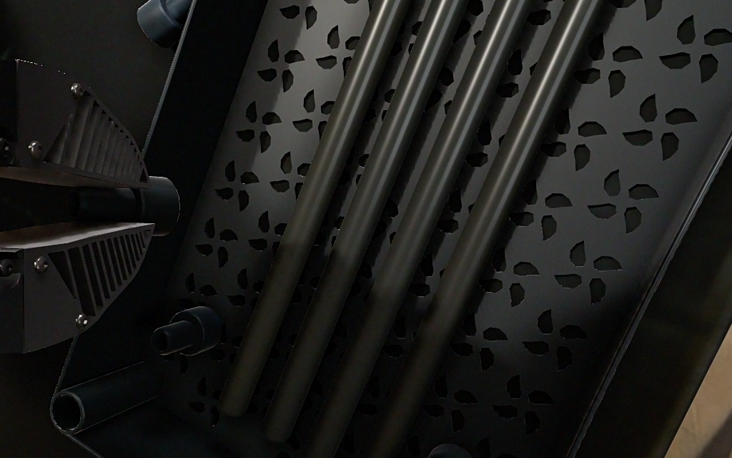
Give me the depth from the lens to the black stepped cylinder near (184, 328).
24.2 cm
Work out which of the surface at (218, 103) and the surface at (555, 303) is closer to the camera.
the surface at (555, 303)
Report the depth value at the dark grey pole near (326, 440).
23.0 cm
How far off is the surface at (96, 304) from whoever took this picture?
14.9 cm
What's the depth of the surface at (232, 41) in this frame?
23.6 cm
